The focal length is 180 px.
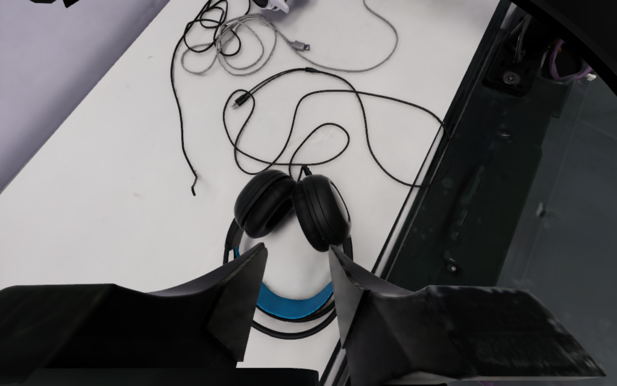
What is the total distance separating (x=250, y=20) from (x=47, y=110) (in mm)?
476

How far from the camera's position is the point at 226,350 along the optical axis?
0.081 meters

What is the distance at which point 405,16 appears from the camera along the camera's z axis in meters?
0.381

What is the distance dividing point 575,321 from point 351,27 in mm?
604

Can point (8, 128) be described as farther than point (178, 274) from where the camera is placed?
Yes

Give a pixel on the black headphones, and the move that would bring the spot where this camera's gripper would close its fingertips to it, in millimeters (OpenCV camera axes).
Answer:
(258, 204), offset (-52, -24, 80)

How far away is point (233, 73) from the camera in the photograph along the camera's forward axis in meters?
0.389

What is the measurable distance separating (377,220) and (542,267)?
0.760ft

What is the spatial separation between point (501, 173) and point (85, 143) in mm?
788

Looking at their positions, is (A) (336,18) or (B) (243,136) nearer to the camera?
(B) (243,136)

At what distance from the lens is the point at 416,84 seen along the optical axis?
34.3cm

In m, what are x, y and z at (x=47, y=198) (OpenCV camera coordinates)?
(-0.519, 0.010, 0.360)

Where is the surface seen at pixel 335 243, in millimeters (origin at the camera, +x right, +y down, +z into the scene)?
(33, 61, 221)

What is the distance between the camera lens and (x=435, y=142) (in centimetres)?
32.6

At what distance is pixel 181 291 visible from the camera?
62 millimetres

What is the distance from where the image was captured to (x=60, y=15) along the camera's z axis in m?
0.347

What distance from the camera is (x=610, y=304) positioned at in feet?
0.791

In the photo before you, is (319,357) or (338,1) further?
(338,1)
